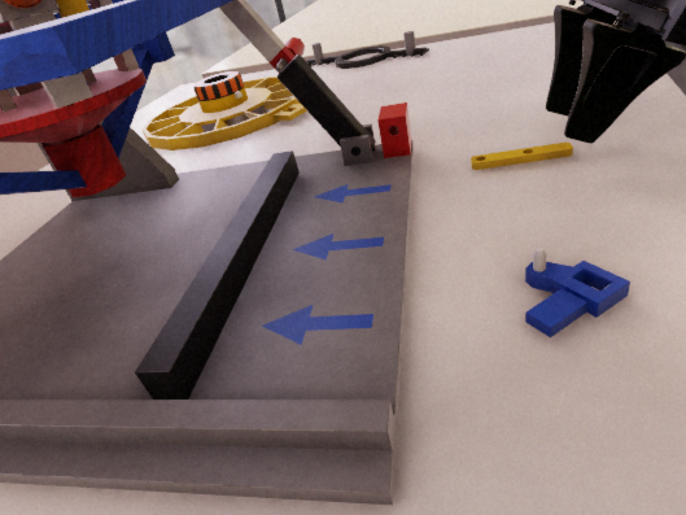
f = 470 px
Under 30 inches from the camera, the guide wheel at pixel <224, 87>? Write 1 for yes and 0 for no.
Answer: 1
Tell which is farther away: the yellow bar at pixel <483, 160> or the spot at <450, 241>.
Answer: The yellow bar at pixel <483, 160>
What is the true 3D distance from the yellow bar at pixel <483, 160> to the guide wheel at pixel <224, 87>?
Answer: Roughly 14.5 inches
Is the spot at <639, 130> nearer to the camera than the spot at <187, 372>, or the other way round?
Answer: The spot at <187, 372>
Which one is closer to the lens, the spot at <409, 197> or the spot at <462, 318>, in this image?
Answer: The spot at <462, 318>
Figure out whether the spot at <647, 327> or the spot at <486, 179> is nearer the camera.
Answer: The spot at <647, 327>
